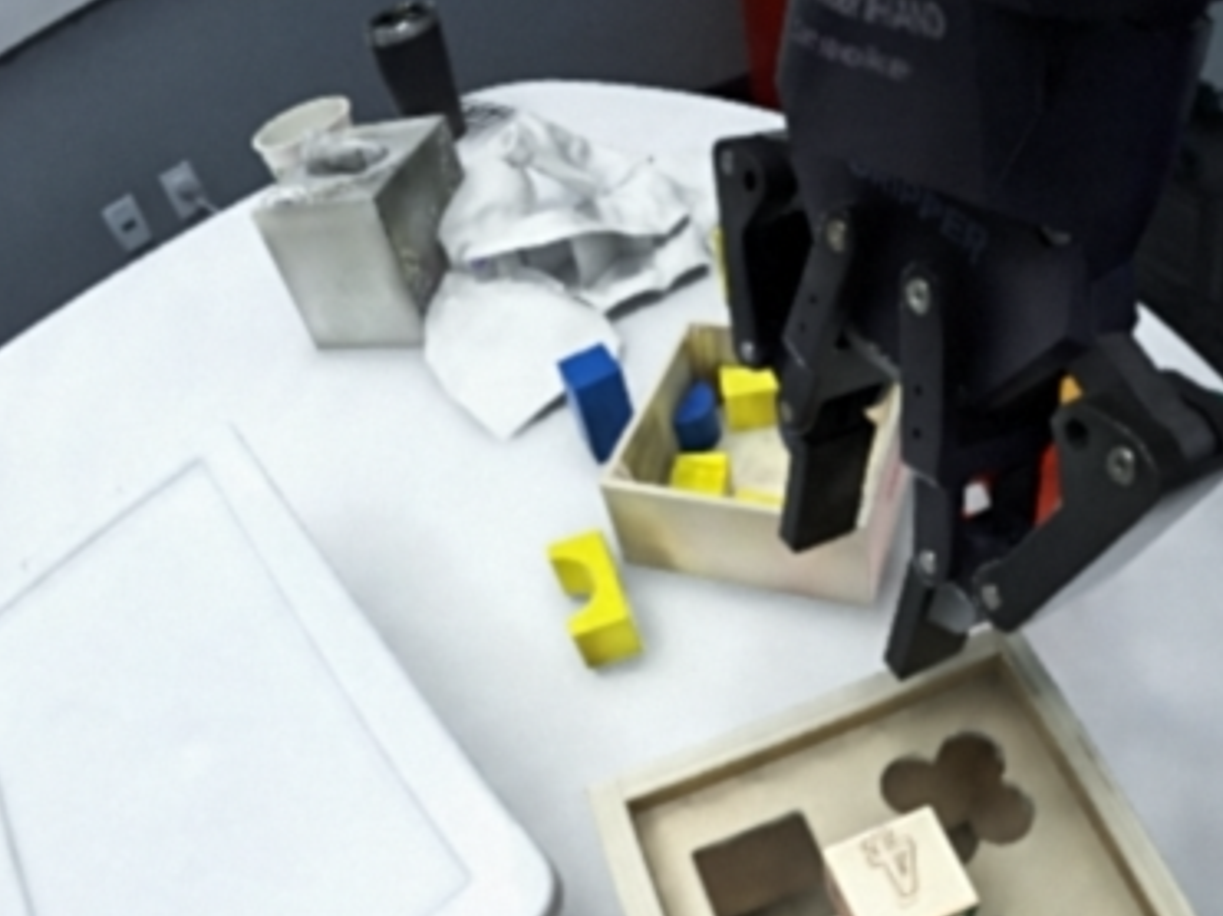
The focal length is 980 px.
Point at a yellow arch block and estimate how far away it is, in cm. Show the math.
Position in the image: (585, 565)
Opposite edges: (572, 537), (614, 661)
Span in the image = √((614 - 572)² + (661 - 537)²) = 131 px
True span ≈ 6.7 cm
Distance from the camera = focal length · true span / span in the image = 980 · 6.7 / 131 = 50.1 cm
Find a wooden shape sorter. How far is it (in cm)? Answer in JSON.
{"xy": [723, 878], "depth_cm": 34.0}
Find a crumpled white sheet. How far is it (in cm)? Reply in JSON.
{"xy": [522, 317], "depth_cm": 62.1}
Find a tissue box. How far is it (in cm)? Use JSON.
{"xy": [344, 265], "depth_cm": 61.2}
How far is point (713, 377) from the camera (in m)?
0.557
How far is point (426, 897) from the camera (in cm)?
28.6
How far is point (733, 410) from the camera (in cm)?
54.4
